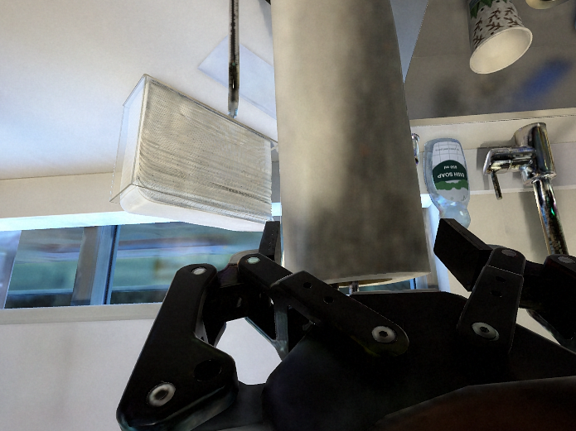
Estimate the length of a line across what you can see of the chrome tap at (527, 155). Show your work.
Physical size ≈ 11.2 cm
Edge pixels: (521, 127), (533, 181)
Size in pixels = √((533 - 521)² + (181 - 127)²) = 55 px
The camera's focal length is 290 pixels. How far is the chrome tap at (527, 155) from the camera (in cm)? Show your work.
Depth = focal length × physical size / size in pixels = 290 × 11.2 / 55 = 59.1 cm
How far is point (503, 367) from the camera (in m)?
0.070
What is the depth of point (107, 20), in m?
0.344
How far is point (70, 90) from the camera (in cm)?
45.0
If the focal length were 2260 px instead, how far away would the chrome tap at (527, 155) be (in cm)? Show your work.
Depth = focal length × physical size / size in pixels = 2260 × 11.2 / 55 = 460.2 cm
